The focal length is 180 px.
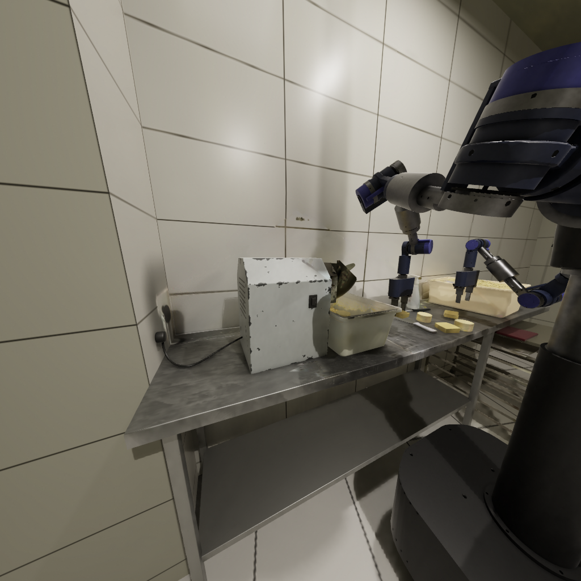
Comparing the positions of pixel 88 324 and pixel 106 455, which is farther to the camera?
pixel 106 455

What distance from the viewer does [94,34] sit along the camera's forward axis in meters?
0.399

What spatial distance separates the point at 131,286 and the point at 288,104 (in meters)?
1.019

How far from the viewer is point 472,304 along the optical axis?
114.9cm

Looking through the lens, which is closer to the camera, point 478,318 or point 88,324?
point 88,324

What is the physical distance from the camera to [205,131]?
0.720 m

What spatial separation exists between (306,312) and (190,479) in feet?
3.279

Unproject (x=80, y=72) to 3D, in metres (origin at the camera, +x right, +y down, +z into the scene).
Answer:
(-0.419, -0.434, 0.349)

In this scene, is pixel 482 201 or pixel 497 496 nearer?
pixel 482 201

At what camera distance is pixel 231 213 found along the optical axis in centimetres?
81.3

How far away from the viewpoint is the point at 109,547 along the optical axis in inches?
21.76

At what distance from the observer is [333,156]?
3.118 ft

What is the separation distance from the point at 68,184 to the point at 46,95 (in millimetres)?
155

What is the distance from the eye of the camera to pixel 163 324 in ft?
2.175

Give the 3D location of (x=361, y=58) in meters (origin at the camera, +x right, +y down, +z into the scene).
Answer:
(0.365, -1.201, 0.905)

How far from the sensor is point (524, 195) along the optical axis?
0.266 metres

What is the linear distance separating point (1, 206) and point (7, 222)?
1.12 inches
